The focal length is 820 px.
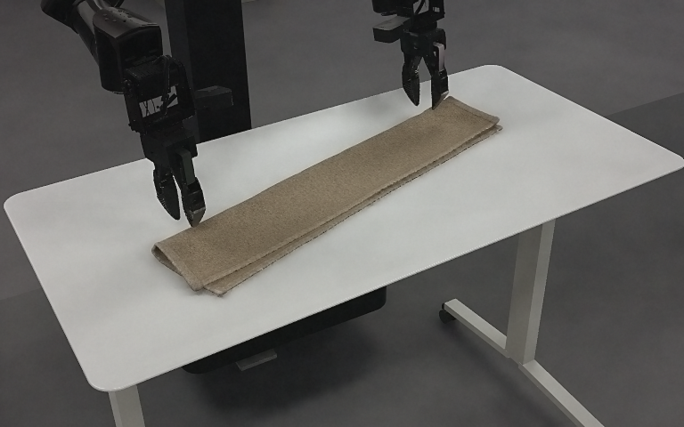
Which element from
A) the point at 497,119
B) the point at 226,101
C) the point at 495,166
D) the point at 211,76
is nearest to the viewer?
the point at 226,101

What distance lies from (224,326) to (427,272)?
148.0 centimetres

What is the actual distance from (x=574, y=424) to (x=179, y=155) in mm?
1327

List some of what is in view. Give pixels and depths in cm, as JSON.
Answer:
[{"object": "long brown towel", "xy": [299, 206], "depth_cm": 148.6}]

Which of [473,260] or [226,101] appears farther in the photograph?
[473,260]

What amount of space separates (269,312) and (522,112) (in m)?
0.843

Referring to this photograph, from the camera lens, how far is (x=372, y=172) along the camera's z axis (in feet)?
5.209

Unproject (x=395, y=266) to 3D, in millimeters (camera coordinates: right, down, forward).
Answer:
(88, 86, 1344)

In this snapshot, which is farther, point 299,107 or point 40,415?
point 299,107

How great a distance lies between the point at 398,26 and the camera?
5.283 feet

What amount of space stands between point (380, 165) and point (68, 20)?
0.628 meters

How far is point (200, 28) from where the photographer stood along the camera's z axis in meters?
2.030

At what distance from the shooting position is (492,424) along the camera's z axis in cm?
210.3

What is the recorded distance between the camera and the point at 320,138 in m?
1.723

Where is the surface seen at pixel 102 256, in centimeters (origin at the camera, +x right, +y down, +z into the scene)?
(-40.0, 7.2, 137.8)

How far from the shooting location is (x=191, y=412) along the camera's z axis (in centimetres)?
214.1

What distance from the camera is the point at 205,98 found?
1339mm

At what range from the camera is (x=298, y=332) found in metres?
2.170
